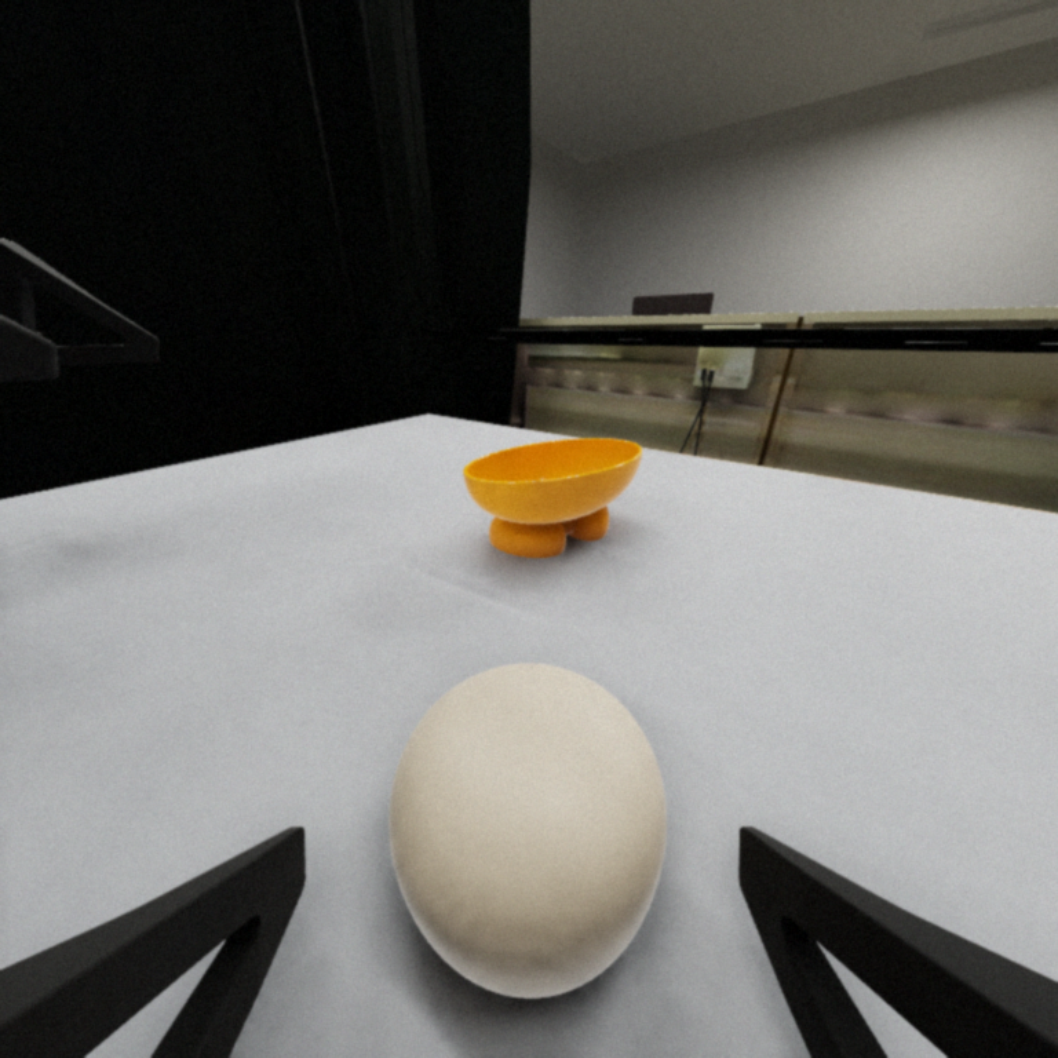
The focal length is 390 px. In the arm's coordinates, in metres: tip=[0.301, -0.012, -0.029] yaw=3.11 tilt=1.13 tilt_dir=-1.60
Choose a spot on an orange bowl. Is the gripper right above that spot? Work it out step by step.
Orange bowl: pixel (522, 492)
Spot straight below the gripper: (523, 896)
Error right in the picture ≈ -0.002 m
Error up in the picture ≈ 0.148 m
Picture right, in the arm's axes = (cos(yaw), sin(yaw)) = (cos(3.11), sin(3.11)) = (-1.000, 0.032)
Picture up, in the arm's axes = (-sin(yaw), cos(yaw)) = (-0.032, -1.000)
Move = error right * picture right + error up * picture up = -0.002 * (-1.000, 0.032) + 0.148 * (-0.032, -1.000) = (-0.003, -0.148) m
Target = tip + move = (0.301, -0.012) + (-0.003, -0.148) = (0.298, -0.160) m
Distance to move = sqrt((-0.003)^2 + (-0.148)^2) = 0.148 m
Lined up (within 0.02 m)? 0.148 >= 0.02, so no
